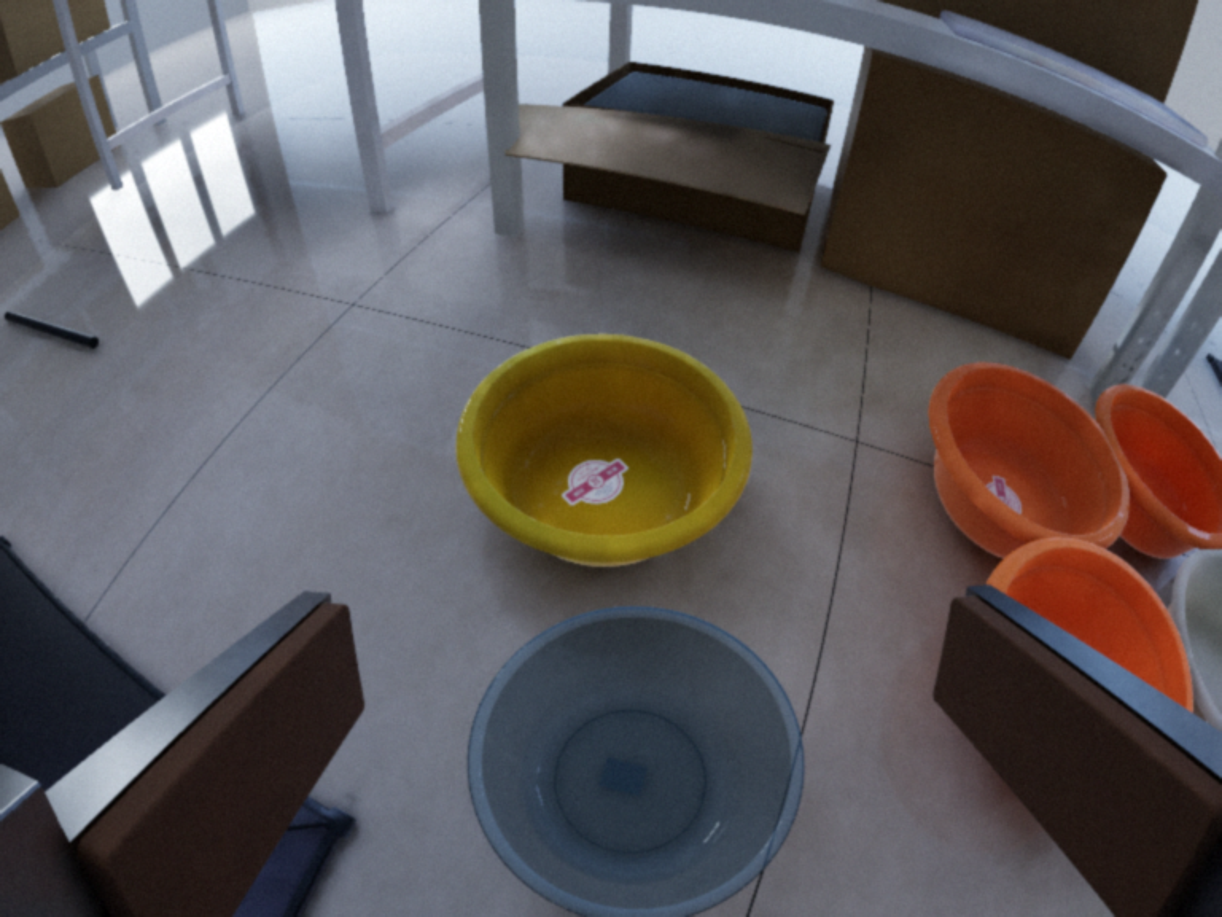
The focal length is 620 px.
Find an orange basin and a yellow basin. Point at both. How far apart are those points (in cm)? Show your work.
Orange basin: pixel (1004, 441), depth ≈ 77.3 cm
Yellow basin: pixel (546, 432), depth ≈ 75.4 cm
Offset across the image ≈ 64.2 cm
Depth offset = 77.3 − 75.4 = 1.9 cm
Distance = √(offset across the image² + depth offset²) = √(64.2² + 1.9²) = 64.2 cm
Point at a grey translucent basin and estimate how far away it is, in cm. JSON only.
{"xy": [592, 792], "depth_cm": 50.1}
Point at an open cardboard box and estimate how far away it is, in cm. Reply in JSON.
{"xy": [732, 185], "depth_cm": 87.6}
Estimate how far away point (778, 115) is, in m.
1.098
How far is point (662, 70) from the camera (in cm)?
124.7
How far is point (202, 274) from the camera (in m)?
1.031
